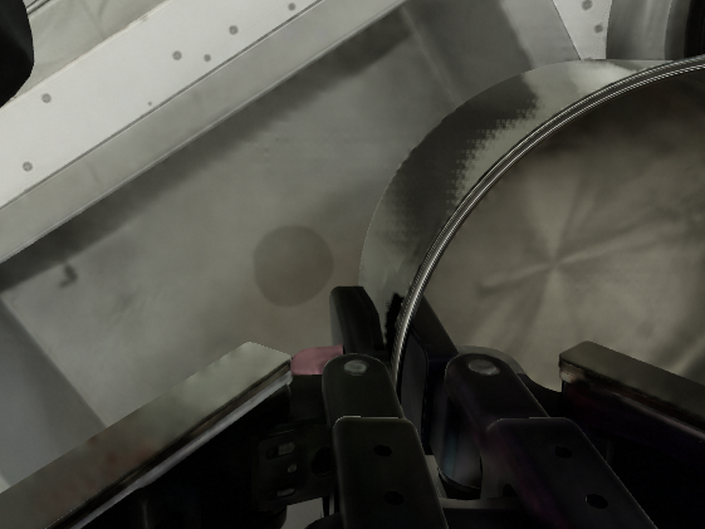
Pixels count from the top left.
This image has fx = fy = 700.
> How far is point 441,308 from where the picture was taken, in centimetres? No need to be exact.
21cm
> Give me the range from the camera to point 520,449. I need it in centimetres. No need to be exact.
10cm
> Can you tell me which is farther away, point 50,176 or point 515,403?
point 50,176
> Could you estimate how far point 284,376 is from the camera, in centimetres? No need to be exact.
12cm
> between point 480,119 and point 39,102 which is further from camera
point 39,102
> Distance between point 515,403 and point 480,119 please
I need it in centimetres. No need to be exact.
7cm
